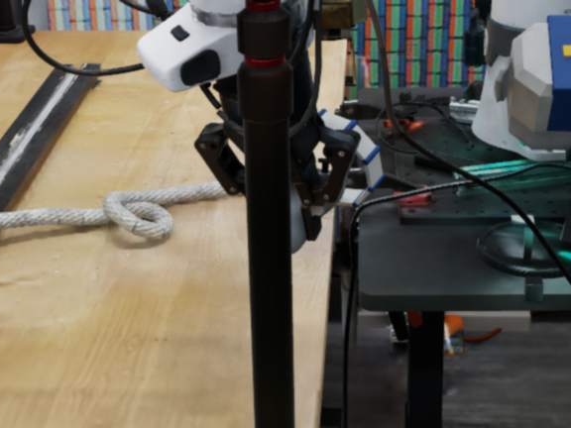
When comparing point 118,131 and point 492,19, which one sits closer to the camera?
point 492,19

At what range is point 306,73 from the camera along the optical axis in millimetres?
868

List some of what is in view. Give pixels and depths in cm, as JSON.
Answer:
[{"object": "blue faceted box", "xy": [561, 108], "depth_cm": 109.6}, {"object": "long black channel bar", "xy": [44, 108], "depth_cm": 156.4}, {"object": "grey rope", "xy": [130, 213], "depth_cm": 121.2}]

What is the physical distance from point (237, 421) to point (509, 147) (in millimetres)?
527

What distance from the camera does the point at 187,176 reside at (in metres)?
1.382

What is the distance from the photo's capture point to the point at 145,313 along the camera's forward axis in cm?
109.5

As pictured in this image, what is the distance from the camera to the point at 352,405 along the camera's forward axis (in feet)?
7.183

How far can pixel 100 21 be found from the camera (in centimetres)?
218.6

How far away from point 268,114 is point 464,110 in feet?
2.591

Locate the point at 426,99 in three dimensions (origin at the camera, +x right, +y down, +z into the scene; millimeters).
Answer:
(194, -157, 1568)

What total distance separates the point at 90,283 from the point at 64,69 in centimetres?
30.2

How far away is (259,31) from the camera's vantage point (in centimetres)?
68.1

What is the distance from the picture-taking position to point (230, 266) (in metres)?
1.176

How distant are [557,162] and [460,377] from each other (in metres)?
1.062

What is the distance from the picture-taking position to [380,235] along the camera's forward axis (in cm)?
120.5

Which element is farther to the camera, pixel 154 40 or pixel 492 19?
pixel 492 19

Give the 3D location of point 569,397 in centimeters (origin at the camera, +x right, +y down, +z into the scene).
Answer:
(54.7, 35.4, 219.4)

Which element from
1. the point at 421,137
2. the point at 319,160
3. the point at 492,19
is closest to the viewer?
the point at 319,160
